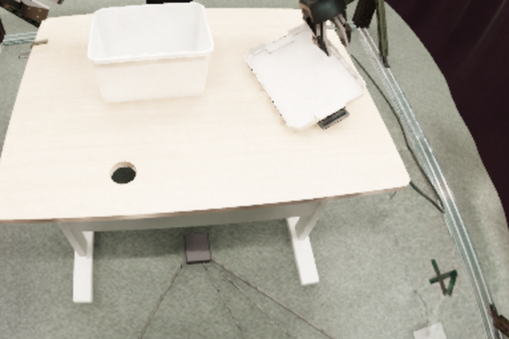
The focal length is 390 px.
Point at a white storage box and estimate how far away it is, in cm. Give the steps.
Position in the image: (157, 60)
Edge pixels: (87, 56), (213, 47)
Apparent span = sqrt((213 - 87)**2 + (56 - 47)**2) = 126 px
Actual span ~ 23.8 cm
Depth = focal length * actual span / apparent span = 390 * 23.8 / 126 = 73.7 cm
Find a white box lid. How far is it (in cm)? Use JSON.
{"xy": [305, 68], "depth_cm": 82.6}
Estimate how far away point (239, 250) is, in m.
1.25
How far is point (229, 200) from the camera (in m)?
0.65
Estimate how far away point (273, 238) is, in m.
1.28
